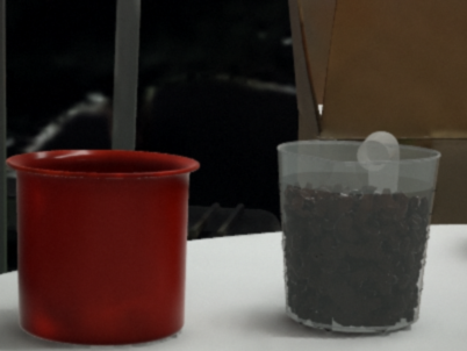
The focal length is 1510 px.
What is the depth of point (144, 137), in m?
2.133
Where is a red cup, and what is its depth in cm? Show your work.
Position in the image: (72, 273)
Endpoints: (17, 248), (186, 248)
Span in the image = 186 - 17 = 169 px
Real span ≈ 7.8 cm
Depth = focal length · real span / span in the image = 1510 · 7.8 / 169 = 69.7 cm
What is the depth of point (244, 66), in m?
2.107
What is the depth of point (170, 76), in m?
2.120
